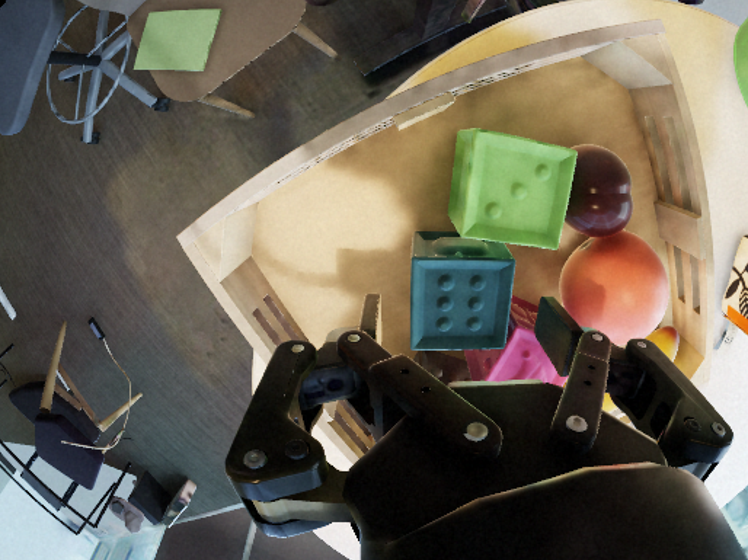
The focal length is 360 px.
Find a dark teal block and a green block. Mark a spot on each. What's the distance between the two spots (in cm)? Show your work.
Dark teal block: at (462, 303), depth ≈ 19.1 cm
Green block: at (496, 201), depth ≈ 16.3 cm
Offset in the image plane ≈ 5.0 cm
Depth offset = 19.1 − 16.3 = 2.8 cm
Total distance = √(offset in the image plane² + depth offset²) = √(5.0² + 2.8²) = 5.7 cm
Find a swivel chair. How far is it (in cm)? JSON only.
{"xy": [137, 90], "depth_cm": 82.9}
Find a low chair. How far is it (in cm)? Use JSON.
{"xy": [58, 432], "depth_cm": 107.2}
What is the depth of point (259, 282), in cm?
22.5
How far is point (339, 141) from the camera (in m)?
0.15
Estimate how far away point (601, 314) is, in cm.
18.3
